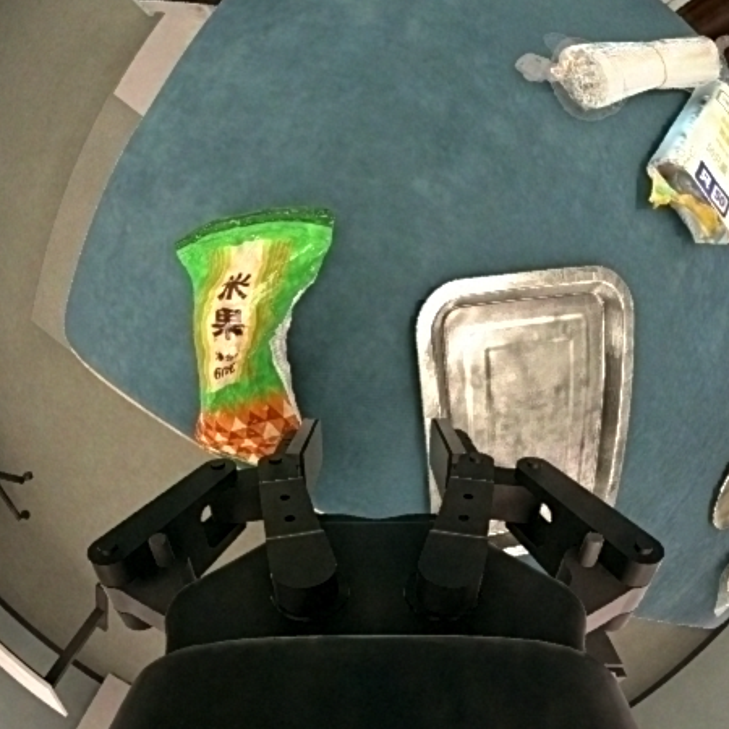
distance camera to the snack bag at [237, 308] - 7.4 inches.
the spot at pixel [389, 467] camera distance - 11.3 inches.
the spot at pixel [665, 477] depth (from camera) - 11.4 inches.
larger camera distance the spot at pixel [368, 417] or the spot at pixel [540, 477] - The spot at pixel [368, 417].
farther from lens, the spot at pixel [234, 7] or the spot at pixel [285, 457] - The spot at pixel [234, 7].
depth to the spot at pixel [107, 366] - 10.9 inches.
